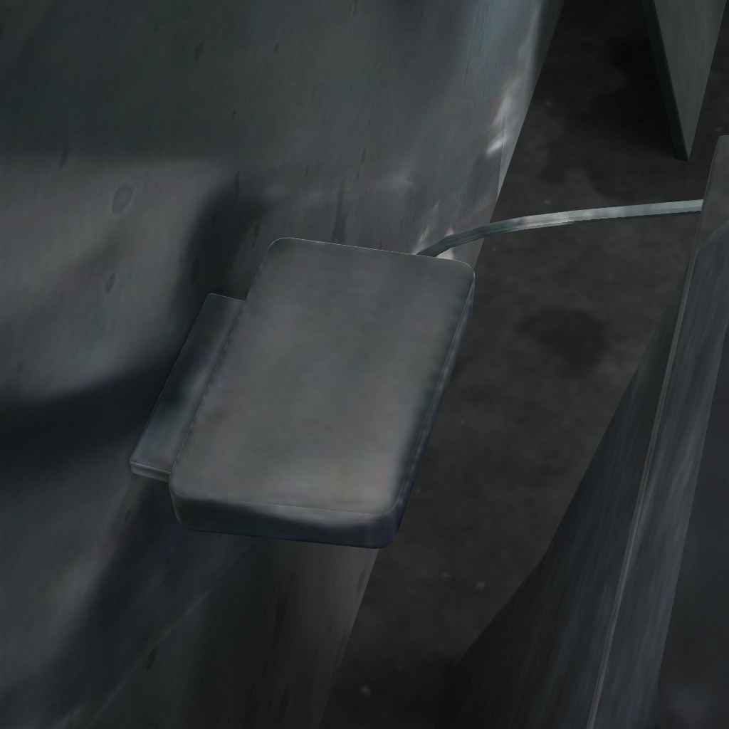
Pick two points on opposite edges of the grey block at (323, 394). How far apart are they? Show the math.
True size ≈ 8.7 cm
Endpoints: (220, 359), (432, 431)
Apparent size = sqrt((432 - 220)^2 + (431 - 359)^2) = 224 px
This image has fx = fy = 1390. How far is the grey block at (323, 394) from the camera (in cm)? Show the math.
Depth = focal length * true size / apparent size = 1390 * 8.7 / 224 = 54.0 cm
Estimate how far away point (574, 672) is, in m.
0.566
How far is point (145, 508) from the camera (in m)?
0.583
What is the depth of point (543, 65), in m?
1.678
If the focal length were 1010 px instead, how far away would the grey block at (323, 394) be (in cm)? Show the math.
Depth = focal length * true size / apparent size = 1010 * 8.7 / 224 = 39.2 cm
